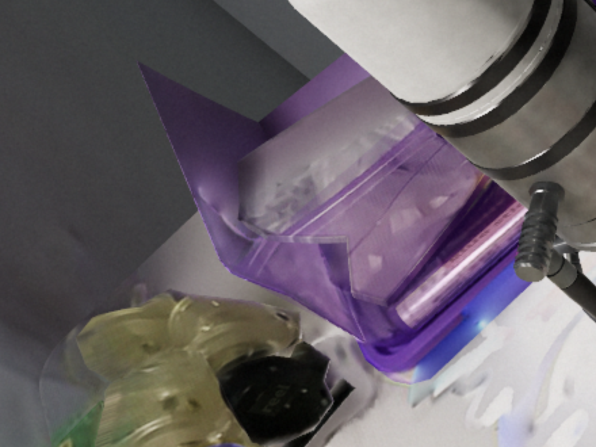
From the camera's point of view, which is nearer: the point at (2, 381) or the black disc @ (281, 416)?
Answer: the black disc @ (281, 416)
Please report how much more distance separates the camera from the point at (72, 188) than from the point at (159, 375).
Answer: about 18 inches
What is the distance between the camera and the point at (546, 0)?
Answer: about 22 inches
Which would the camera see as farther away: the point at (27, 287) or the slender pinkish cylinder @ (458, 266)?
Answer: the point at (27, 287)
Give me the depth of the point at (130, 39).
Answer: about 73 inches
